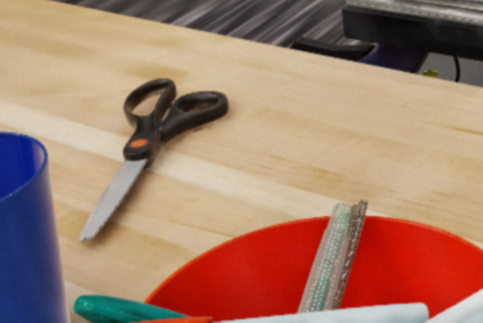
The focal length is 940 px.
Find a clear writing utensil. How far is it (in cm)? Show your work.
Pixel: (325, 273)
Edges: (317, 252), (353, 263)
Size in pixels = √((353 - 317)² + (263 - 252)²) = 38 px
Actual size ≈ 1.4 cm
Distance = focal length · actual size / size in pixels = 940 · 1.4 / 38 = 34.6 cm
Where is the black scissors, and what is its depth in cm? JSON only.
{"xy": [132, 151], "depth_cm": 59.2}
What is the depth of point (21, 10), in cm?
91.4
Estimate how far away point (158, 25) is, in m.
0.848
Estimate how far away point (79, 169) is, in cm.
60.6
